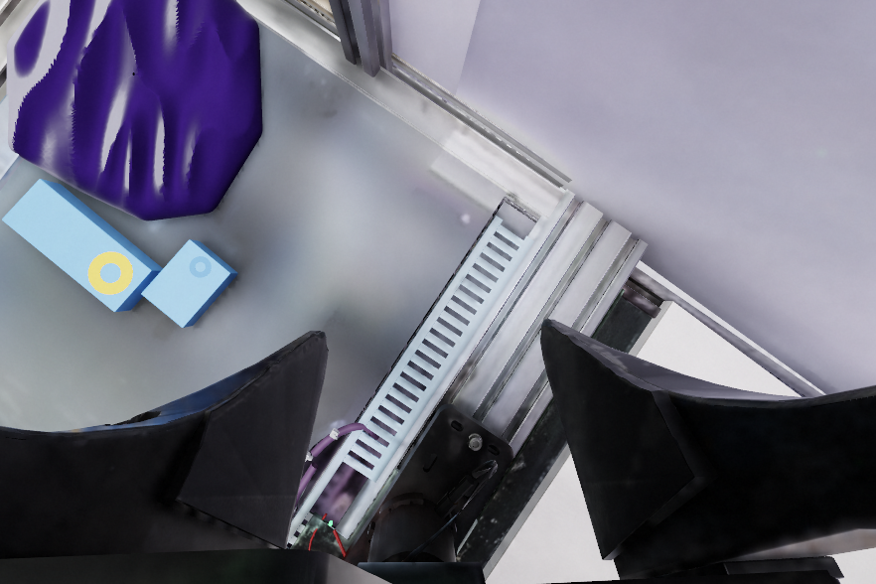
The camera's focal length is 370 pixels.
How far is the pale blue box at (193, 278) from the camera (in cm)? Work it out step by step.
Actual size ≈ 5.8 cm
Opposite edges: (164, 312), (215, 254)
Apparent size = √((215 - 164)² + (312 - 254)²) = 77 px
Distance = focal length × actual size / apparent size = 370 × 5.8 / 77 = 27.9 cm
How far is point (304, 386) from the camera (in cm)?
12.6
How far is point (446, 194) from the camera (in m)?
0.314
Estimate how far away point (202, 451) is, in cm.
7.2
